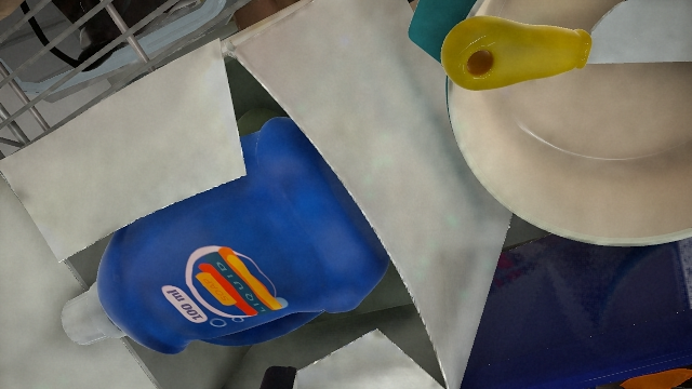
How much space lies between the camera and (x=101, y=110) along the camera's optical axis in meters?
0.211

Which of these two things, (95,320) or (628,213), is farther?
(628,213)

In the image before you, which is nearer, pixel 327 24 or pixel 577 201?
pixel 327 24

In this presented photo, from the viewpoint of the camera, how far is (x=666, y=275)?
23.1 cm

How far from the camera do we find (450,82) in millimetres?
246

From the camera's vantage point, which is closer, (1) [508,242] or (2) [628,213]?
(2) [628,213]

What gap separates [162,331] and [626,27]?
0.200 metres

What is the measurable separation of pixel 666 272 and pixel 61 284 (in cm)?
23.1

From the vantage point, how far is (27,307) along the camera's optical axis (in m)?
0.254

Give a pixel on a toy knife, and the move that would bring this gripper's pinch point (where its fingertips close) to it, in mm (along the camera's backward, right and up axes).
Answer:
(650,32), offset (-74, 81, 110)

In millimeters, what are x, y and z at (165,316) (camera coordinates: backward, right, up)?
(-223, -62, -42)

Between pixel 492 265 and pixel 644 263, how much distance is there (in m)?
0.062

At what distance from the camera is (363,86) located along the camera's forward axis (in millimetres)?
227

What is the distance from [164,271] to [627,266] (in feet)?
0.568

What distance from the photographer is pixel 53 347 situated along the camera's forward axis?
0.259 metres

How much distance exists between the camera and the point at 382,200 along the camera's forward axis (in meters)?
0.205

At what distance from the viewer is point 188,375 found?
0.951ft

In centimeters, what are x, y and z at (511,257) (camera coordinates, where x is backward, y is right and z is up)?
(-32.2, 8.3, -3.1)
